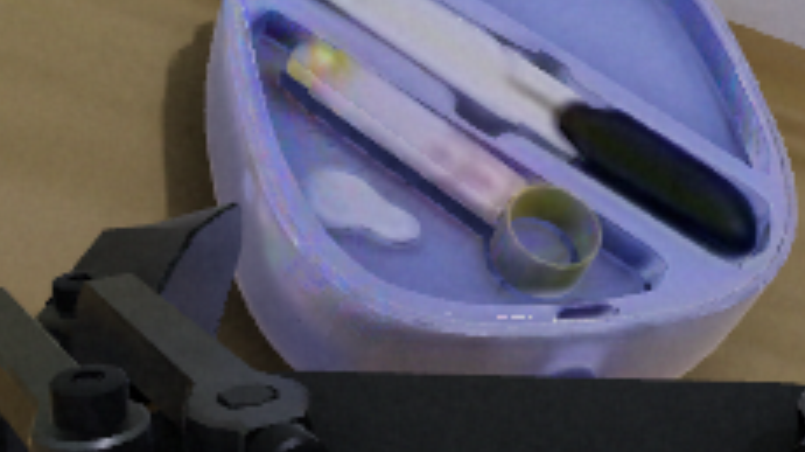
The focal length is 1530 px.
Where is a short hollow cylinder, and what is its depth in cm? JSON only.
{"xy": [526, 278], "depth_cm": 29.6}
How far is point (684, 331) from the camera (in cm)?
29.8
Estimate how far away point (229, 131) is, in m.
0.311
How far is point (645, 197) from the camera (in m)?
0.309
